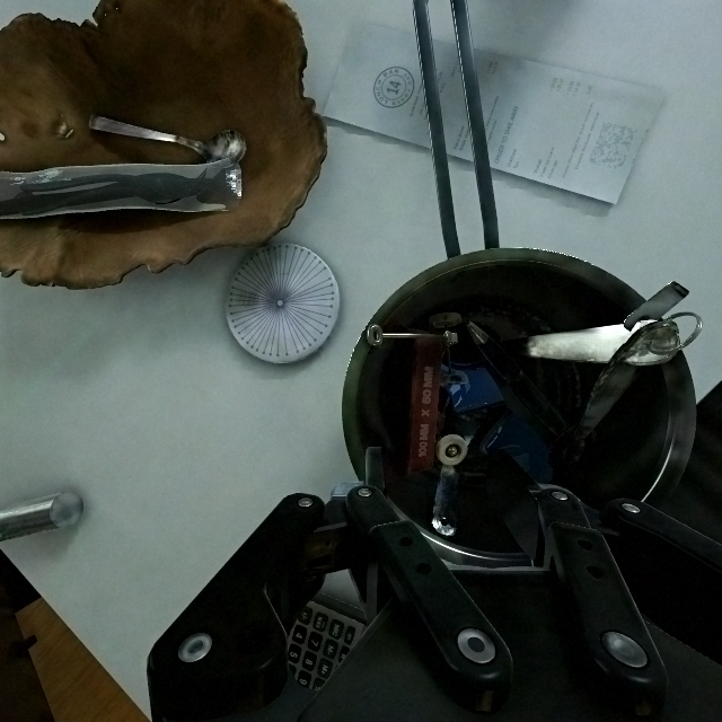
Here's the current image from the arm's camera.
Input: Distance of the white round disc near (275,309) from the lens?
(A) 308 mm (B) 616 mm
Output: A
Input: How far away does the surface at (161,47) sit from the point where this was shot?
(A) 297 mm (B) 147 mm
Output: A
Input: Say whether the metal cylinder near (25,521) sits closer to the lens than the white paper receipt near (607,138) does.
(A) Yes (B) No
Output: B
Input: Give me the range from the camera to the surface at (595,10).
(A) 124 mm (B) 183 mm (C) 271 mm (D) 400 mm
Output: C
